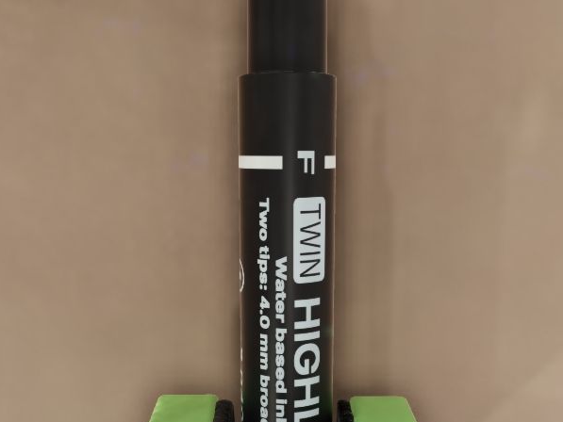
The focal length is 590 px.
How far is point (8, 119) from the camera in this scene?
0.259ft

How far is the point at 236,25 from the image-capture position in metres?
0.078

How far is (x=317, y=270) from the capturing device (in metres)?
0.061

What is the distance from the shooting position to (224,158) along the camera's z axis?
8.0cm

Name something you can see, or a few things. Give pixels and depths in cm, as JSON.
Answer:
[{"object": "black pen", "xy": [276, 307], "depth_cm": 6.1}]

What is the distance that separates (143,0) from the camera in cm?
7.7

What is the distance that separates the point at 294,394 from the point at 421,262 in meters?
0.029

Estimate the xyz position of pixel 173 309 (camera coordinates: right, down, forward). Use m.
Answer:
(-0.015, 0.014, 0.082)

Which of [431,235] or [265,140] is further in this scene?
[431,235]

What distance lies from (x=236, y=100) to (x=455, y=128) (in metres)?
0.030

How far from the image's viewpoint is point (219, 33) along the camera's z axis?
3.07 inches

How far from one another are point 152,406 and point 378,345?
0.109 feet

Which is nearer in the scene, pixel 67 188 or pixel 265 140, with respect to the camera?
pixel 265 140

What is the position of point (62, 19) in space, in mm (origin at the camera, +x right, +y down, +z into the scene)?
(-29, -25, 78)

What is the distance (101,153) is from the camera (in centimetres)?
7.9

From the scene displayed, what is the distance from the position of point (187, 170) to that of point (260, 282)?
2.5 centimetres

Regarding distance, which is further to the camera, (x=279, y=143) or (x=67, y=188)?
(x=67, y=188)

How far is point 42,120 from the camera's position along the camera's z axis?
3.11 inches
